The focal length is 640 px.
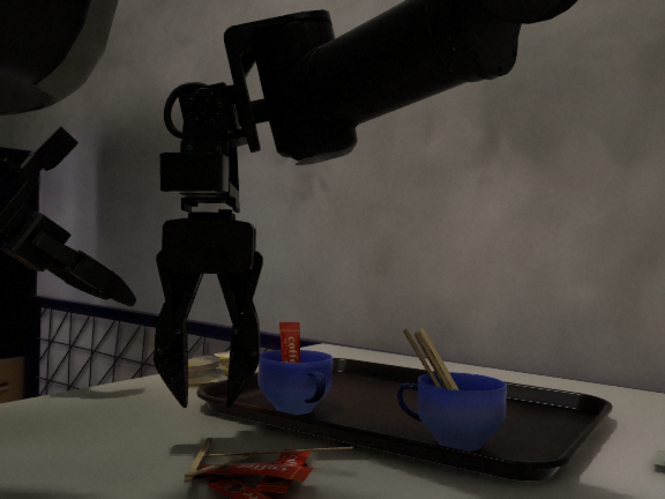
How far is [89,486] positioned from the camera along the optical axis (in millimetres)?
502

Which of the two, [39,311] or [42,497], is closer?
[42,497]

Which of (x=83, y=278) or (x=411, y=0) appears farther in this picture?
(x=83, y=278)

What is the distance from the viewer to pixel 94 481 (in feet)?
1.685

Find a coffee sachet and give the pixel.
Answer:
(290, 469)

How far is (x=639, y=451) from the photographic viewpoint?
2.108 feet

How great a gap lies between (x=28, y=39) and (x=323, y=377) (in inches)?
18.57

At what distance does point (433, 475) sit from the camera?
55.4 centimetres

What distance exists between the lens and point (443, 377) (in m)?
0.661

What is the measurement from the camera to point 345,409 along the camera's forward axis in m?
0.751

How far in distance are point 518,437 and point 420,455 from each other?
0.137 meters

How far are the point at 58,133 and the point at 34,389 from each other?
4.593 feet

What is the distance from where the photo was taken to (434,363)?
2.208ft

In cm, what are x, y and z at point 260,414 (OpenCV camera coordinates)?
(-7.6, 17.4, 68.1)

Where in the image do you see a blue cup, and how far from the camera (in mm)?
(291,390), 698 mm

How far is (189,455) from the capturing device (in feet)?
1.908

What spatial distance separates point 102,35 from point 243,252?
26.0cm

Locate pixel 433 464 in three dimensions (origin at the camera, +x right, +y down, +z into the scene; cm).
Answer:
(9.1, 19.4, 58.0)

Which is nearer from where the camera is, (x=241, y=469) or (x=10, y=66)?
(x=10, y=66)
